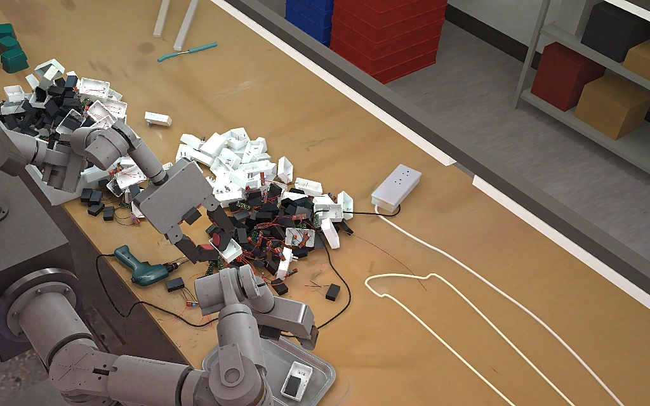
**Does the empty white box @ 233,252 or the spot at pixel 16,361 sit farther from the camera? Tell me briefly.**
The spot at pixel 16,361, it's more distant.

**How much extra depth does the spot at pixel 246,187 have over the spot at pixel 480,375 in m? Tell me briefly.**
Estimated 0.35 m.

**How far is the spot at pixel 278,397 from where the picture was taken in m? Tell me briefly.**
It's 1.80 m away.

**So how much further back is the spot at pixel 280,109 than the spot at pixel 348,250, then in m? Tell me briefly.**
The spot at pixel 280,109 is 0.54 m farther back.

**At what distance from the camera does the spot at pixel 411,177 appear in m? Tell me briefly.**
2.43 m.

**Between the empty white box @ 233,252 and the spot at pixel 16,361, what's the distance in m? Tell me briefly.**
Around 1.26 m.

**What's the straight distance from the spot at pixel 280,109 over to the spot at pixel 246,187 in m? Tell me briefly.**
I'd say 0.60 m.

